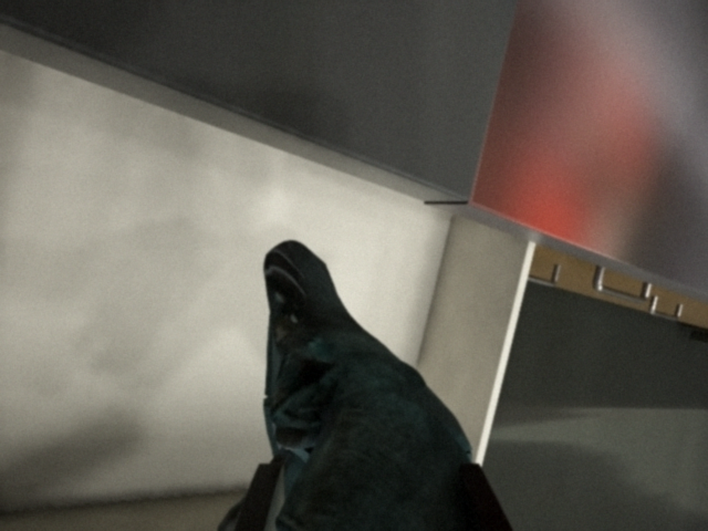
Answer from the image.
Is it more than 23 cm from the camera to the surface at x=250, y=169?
yes
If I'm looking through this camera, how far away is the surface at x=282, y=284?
approximately 20.8 cm
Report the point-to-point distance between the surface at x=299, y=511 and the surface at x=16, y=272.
approximately 26.8 cm
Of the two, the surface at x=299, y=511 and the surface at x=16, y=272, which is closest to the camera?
the surface at x=299, y=511
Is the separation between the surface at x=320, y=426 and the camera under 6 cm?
no
